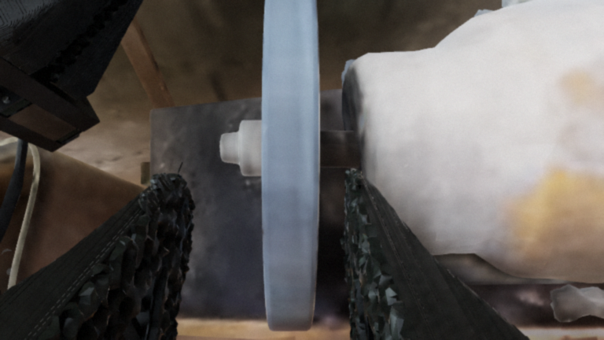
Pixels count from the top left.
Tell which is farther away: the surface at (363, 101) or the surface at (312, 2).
surface at (363, 101)
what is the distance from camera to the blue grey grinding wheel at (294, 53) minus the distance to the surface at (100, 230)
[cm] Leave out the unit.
4.1
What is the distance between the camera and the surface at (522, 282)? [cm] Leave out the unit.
21.6
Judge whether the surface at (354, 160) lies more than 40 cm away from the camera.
no
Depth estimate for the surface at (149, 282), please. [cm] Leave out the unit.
7.4
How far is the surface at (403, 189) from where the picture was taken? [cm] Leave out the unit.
12.5
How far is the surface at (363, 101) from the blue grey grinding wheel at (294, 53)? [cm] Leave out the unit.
4.0
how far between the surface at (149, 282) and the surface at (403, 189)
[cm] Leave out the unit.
7.7
